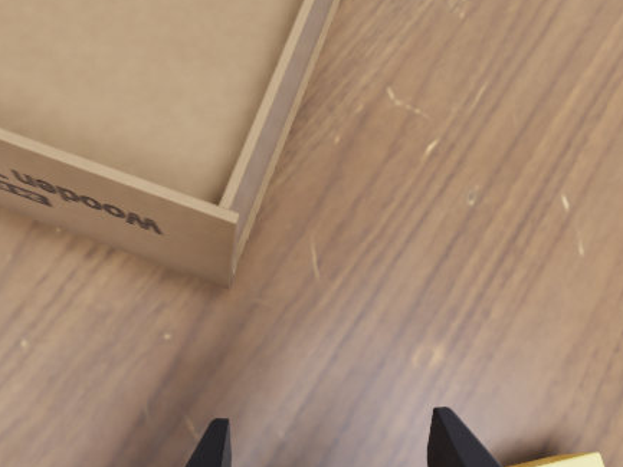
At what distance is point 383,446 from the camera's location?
22.6 cm

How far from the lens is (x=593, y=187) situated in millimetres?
268

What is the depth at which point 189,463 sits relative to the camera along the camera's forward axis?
4.62 inches

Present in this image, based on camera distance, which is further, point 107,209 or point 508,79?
point 508,79

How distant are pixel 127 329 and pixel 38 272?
0.036 metres

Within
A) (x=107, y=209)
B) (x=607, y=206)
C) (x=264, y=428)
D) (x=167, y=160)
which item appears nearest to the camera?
(x=107, y=209)

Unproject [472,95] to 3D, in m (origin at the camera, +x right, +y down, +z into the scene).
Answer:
(0.062, -0.054, 0.275)

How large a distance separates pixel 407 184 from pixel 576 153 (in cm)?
6.9

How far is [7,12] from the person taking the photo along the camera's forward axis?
10.11 inches

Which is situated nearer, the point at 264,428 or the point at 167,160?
the point at 264,428

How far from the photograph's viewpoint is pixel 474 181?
10.33 inches

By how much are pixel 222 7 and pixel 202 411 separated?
0.497ft

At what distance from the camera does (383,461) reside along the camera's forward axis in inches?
8.85

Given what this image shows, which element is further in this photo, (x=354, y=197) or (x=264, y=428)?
(x=354, y=197)

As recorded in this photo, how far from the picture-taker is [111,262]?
23.4cm

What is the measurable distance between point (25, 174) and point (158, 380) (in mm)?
77

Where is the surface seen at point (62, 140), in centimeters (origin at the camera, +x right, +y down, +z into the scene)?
(-8.7, -3.3, 24.3)

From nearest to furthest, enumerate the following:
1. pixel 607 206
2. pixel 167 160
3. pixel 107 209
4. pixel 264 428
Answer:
1. pixel 107 209
2. pixel 264 428
3. pixel 167 160
4. pixel 607 206

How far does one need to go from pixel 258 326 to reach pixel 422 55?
0.415 ft

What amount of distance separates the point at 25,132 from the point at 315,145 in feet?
0.338

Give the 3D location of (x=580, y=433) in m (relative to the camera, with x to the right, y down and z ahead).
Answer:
(0.088, 0.066, 0.236)

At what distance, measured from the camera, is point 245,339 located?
232 mm

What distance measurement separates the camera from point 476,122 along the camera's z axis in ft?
0.889
